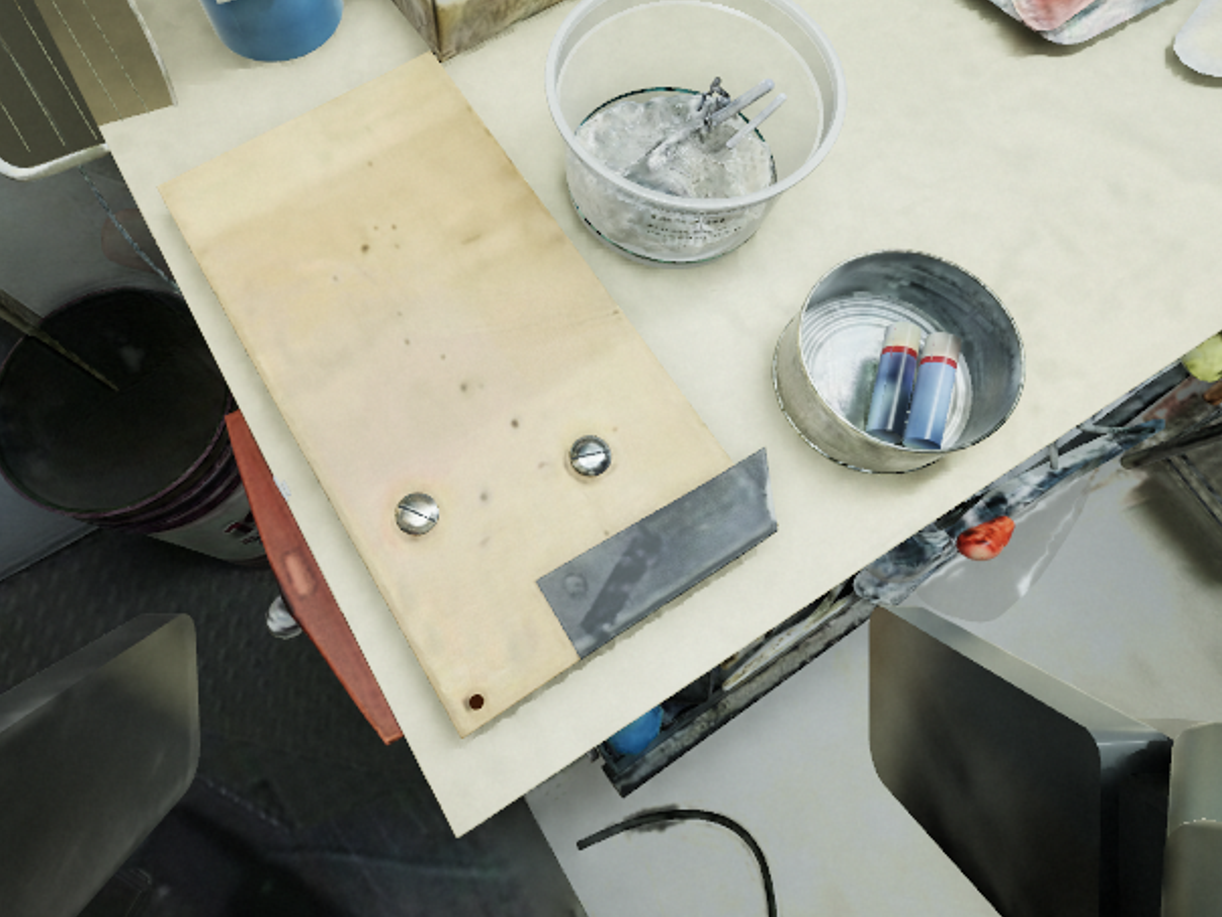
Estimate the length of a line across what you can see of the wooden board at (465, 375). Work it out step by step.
Real span ≈ 13.7 cm
Opposite edges: (308, 463), (610, 295)
Span in the image = √((610 - 308)² + (463 - 295)²) = 346 px
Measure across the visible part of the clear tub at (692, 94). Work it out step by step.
Real span ≈ 11.3 cm
Opposite edges: (578, 2), (778, 202)
Span in the image = √((778 - 578)² + (202 - 2)²) = 283 px
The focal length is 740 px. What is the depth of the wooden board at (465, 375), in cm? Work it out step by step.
Distance from the camera = focal length · real span / span in the image = 740 · 13.7 / 346 = 29.3 cm
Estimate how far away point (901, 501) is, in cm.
29.8
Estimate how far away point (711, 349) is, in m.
0.32
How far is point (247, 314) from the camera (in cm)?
30.1
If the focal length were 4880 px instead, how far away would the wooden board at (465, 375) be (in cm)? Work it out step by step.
Distance from the camera = focal length · real span / span in the image = 4880 · 13.7 / 346 = 193.2 cm
